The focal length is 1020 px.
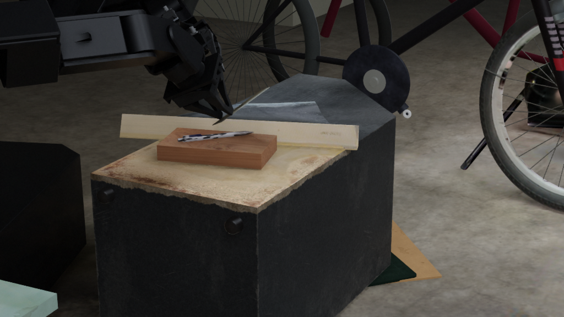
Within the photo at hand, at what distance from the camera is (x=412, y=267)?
7.211 feet

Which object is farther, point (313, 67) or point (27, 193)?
point (313, 67)

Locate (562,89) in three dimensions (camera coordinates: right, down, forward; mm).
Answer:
(661, -163, 2410)

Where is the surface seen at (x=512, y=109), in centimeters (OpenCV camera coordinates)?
(63.4, -13.4, 280.9)

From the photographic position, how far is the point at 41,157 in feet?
7.047

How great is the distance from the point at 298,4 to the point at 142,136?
1064 mm

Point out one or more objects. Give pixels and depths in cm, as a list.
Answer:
- brown wooden block (250,144): 181.7 cm
- bicycle (518,36): 249.5 cm
- light brown sheet (410,258): 224.0 cm

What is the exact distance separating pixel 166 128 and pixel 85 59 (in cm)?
46.2

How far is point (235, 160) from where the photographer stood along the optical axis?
5.857 feet

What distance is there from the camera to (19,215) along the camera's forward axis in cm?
185.9

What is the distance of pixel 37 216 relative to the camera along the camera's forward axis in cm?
194.9

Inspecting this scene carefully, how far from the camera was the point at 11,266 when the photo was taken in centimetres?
183.5

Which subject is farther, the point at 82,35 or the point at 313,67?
the point at 313,67

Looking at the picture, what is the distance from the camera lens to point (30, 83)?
4.849 ft

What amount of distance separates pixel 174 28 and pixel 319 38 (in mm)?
1342

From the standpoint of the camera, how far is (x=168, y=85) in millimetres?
1677

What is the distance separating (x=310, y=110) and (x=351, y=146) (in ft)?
0.826

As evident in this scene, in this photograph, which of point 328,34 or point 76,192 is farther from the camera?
point 328,34
